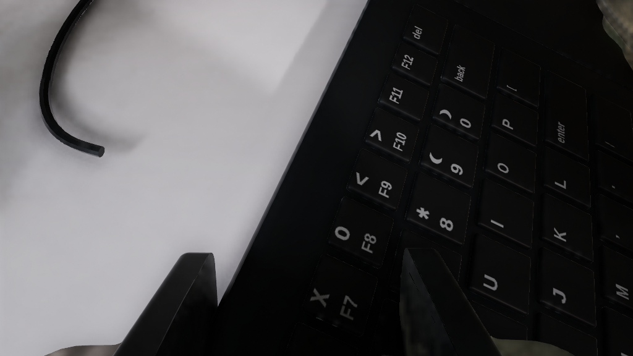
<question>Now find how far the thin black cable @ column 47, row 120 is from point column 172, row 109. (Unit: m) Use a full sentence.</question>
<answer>From point column 172, row 109 to the thin black cable @ column 47, row 120 it is 0.034 meters.</answer>
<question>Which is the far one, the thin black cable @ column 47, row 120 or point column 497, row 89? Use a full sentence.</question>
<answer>Checking the thin black cable @ column 47, row 120 against point column 497, row 89, the farther from the camera turns out to be point column 497, row 89.</answer>
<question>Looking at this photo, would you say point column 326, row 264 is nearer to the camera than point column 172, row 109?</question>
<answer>yes</answer>
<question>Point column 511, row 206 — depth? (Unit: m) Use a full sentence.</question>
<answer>Point column 511, row 206 appears at a camera distance of 0.120 meters.</answer>
